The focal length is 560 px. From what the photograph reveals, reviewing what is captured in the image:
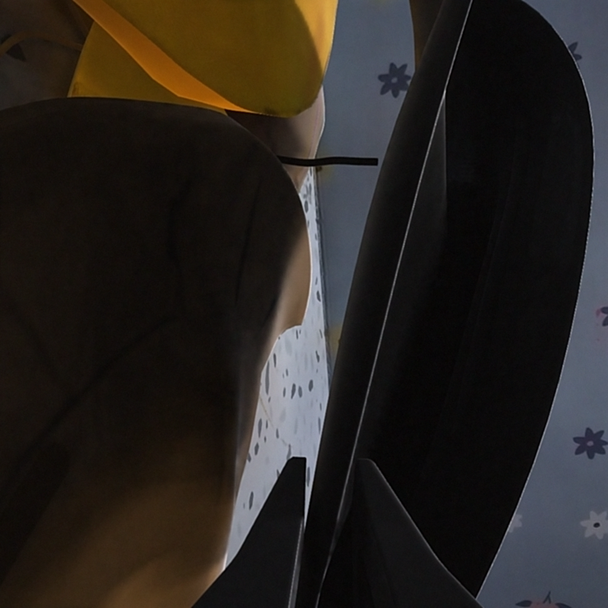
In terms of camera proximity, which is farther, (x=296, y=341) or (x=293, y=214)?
(x=296, y=341)

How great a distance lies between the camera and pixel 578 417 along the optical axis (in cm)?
67.0

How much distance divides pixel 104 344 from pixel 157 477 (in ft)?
0.203

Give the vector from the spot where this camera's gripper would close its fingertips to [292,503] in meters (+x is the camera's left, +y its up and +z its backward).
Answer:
(0.007, 0.004, 0.022)

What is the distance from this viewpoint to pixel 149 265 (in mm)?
212

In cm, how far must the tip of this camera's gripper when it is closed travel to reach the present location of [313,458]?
54.6

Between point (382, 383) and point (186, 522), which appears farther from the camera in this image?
point (186, 522)

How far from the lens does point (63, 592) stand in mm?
196

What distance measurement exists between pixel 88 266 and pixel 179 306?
4.8cm

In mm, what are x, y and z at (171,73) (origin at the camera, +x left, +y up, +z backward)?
(59, 102, -250)

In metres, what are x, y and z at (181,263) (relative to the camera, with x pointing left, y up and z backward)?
(0.050, 0.016, -0.228)

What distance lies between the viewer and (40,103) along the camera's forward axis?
0.539 ft

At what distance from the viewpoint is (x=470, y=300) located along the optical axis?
7.90 inches

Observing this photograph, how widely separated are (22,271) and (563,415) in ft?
2.158

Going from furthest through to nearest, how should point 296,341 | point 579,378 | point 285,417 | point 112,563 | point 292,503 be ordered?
point 579,378
point 296,341
point 285,417
point 112,563
point 292,503

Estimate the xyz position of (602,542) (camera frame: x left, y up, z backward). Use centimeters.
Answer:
(-36.3, -29.0, -68.5)

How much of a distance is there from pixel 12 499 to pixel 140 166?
114 mm

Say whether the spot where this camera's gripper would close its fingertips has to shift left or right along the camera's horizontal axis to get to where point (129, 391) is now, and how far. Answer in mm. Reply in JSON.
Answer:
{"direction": "left", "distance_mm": 69}

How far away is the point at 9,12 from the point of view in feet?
0.704

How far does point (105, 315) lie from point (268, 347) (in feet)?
0.592

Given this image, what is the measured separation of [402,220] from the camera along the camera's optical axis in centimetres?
9.0

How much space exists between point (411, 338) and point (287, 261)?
0.189m

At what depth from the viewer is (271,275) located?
1.077 feet

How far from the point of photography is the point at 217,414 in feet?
0.766

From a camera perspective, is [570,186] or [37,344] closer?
[570,186]

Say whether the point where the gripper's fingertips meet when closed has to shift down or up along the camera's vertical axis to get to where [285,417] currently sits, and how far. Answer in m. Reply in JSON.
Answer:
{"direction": "down", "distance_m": 0.074}

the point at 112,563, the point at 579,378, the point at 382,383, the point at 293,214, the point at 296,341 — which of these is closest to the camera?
the point at 382,383
